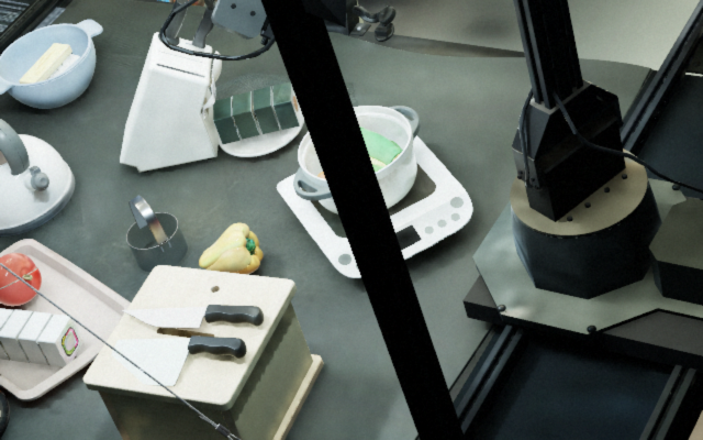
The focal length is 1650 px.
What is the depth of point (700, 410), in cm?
143.5
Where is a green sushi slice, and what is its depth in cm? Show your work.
Pixel: (226, 121)
Edges: (220, 99), (229, 142)
Size in pixels = √((229 − 220)² + (142 − 99)²) = 44 px
Actual size ≈ 5.0 cm
Depth = focal length × actual size ÷ size in pixels = 1650 × 5.0 ÷ 44 = 187.5 cm
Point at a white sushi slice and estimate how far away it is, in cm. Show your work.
Pixel: (15, 352)
Edges: (14, 360), (17, 310)
Size in pixels = √((17 − 14)² + (360 − 310)²) = 50 px
Actual size ≈ 5.0 cm
Depth = focal length × actual size ÷ size in pixels = 1650 × 5.0 ÷ 50 = 165.0 cm
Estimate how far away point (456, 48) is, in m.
1.878
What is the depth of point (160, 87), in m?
1.766
